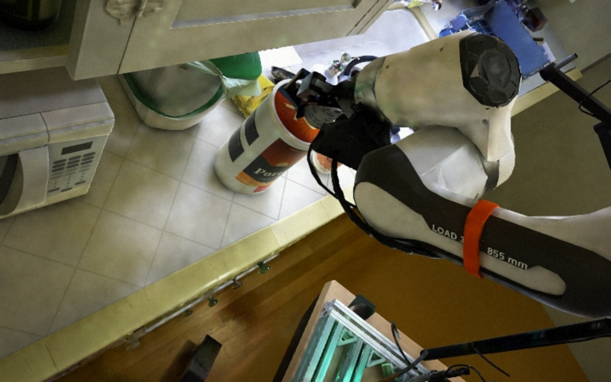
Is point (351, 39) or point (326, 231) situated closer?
point (351, 39)

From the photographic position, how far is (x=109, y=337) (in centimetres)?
69.0

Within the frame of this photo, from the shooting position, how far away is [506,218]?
13.83 inches

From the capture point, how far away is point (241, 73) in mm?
755

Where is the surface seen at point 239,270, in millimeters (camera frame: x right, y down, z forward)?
(-125, 151, 852)

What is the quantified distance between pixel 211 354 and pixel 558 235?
1422 mm

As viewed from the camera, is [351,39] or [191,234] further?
[351,39]

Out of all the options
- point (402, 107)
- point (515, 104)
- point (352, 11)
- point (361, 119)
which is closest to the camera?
point (402, 107)

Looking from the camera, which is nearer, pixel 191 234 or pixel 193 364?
pixel 191 234

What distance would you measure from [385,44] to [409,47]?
0.318 feet

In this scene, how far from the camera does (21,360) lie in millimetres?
620

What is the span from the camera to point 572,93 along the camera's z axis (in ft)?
3.03

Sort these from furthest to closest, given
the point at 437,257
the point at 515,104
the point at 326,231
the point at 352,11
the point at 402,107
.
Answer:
the point at 326,231 → the point at 515,104 → the point at 352,11 → the point at 402,107 → the point at 437,257

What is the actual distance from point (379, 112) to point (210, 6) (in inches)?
8.62

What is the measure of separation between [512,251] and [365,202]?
14.8 cm

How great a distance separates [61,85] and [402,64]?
401 millimetres

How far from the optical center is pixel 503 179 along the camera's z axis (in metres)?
0.47

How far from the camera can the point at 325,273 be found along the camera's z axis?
6.819ft

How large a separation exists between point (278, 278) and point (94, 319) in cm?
127.6

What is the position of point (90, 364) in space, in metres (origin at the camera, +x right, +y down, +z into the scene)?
(-0.696, 0.559, 1.443)

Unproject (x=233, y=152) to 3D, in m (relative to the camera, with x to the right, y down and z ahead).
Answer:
(-0.136, -0.073, 0.844)

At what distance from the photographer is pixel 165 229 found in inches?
31.72

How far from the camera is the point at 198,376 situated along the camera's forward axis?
146.9 centimetres
